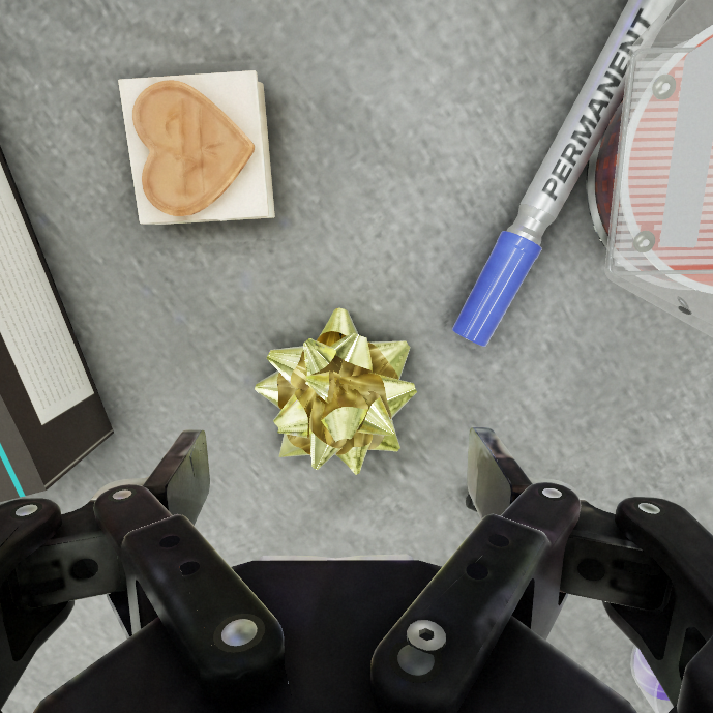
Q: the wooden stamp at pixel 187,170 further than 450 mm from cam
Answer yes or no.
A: No
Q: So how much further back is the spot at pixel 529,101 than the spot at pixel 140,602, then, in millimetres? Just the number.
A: 116
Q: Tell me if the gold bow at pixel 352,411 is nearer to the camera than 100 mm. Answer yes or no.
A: No
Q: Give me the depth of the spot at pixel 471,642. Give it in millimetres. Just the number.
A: 69
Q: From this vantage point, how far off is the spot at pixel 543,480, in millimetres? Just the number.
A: 131
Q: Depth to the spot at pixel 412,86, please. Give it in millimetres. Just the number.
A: 202
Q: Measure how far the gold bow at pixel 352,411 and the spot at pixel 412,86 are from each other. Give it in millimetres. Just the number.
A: 132
